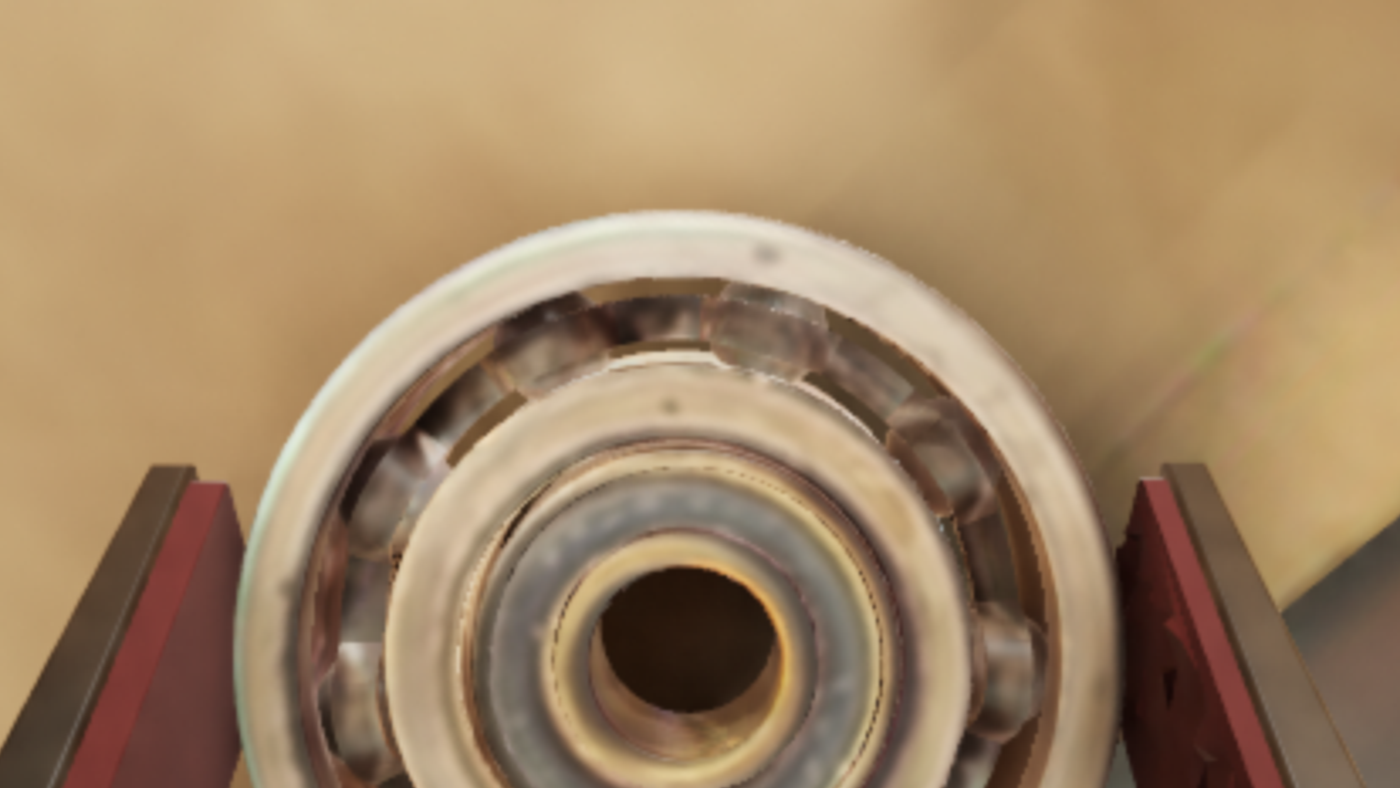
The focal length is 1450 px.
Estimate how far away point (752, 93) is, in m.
0.152
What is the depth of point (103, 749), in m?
0.096
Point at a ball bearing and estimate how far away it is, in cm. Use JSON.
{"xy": [985, 779], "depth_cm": 12.6}
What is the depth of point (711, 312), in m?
0.124
